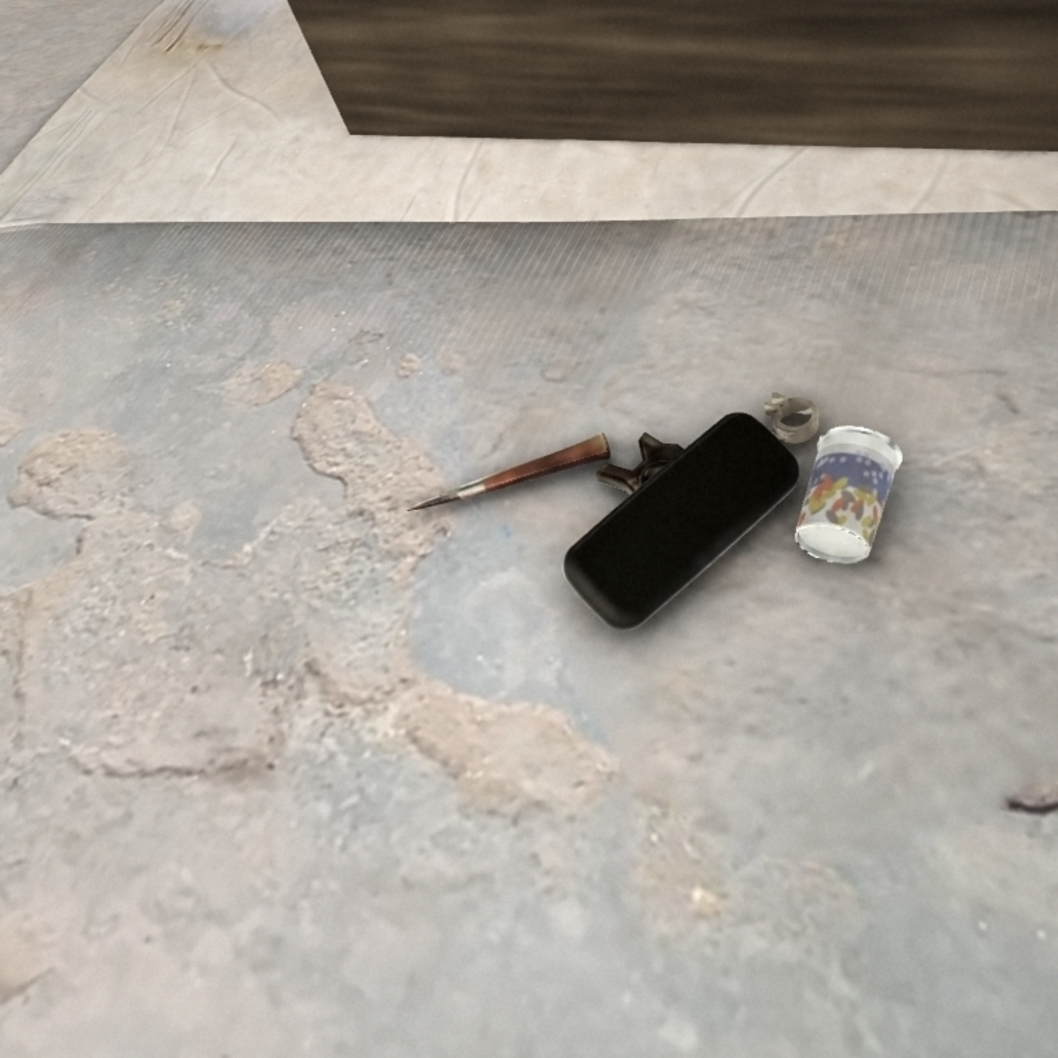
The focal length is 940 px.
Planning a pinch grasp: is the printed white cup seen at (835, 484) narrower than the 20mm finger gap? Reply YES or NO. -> NO
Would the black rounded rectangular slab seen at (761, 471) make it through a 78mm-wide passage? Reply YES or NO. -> YES
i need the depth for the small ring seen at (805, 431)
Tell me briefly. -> I'd say 433mm.
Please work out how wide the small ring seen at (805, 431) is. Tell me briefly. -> Around 26mm, I'd say.
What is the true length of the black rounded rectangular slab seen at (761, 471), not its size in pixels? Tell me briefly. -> 114mm, roughly.
